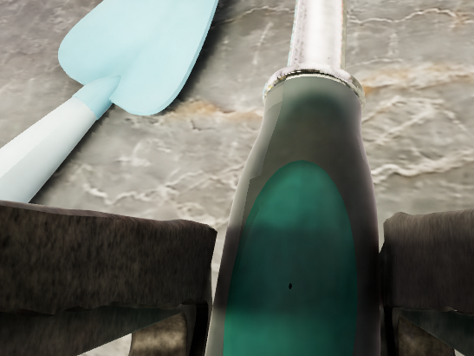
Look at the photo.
The gripper should point straight at the light blue utensil near <114, 47>. How far must it move in each in-plane direction? Give it in inches. No need to be exact. Just the number. Positive means left and down. [3, -1]
Would a 4 in advance of the TCP along its approach vector fall short of the light blue utensil near <114, 47>? True or false? True.
